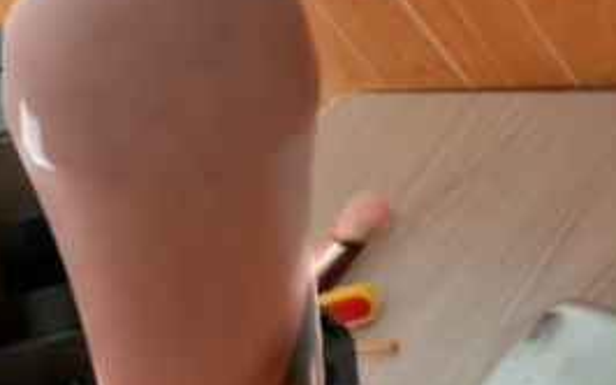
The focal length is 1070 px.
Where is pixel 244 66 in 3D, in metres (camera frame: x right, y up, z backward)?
(-0.003, 0.005, -0.047)

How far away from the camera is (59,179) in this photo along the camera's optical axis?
0.049 metres

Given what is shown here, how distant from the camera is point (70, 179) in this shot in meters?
0.049

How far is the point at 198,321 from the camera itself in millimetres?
54

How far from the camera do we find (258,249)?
0.053 metres

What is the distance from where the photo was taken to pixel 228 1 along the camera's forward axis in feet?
0.156

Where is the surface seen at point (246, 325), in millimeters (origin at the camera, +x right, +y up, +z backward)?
(-3, -7, -55)

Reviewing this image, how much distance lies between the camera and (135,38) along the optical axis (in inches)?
1.81

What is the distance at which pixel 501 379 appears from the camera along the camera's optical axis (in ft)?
1.102

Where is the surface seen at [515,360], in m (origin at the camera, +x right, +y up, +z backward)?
(0.066, -0.053, -0.338)

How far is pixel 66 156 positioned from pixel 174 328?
1.1cm

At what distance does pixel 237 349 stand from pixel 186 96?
0.051 ft

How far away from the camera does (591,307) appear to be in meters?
0.334

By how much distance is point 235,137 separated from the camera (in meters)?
0.048
